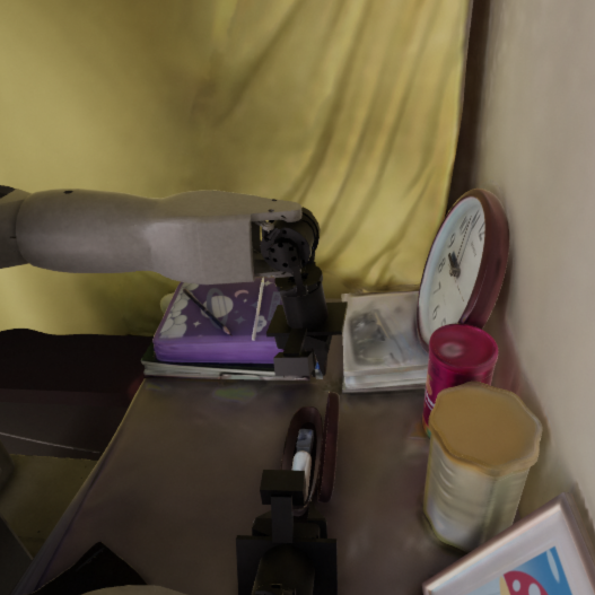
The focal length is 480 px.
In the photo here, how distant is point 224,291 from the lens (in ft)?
2.767

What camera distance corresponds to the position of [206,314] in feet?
2.639

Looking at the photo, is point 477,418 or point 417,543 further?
point 417,543

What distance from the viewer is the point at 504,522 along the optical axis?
526 mm

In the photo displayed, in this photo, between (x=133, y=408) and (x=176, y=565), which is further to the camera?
(x=133, y=408)

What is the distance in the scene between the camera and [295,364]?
57.2 centimetres

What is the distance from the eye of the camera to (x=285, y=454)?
64.9 cm

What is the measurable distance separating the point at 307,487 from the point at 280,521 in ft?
0.455

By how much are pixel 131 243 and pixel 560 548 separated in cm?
51.5

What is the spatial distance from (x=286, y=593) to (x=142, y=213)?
0.410m

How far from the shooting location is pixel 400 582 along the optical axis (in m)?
0.539

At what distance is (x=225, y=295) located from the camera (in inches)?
32.85

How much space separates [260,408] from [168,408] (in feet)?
0.466

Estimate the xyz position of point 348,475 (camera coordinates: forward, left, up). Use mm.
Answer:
(644, -67, -232)

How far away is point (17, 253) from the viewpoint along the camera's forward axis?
58.6 cm

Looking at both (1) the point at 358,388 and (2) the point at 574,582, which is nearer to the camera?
(2) the point at 574,582

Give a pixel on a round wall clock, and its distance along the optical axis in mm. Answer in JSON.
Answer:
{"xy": [453, 268], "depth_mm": 728}

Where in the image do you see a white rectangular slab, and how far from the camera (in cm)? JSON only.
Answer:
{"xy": [358, 379], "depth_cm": 74.5}

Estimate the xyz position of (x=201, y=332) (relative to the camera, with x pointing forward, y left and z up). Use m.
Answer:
(0.773, 0.152, -0.055)
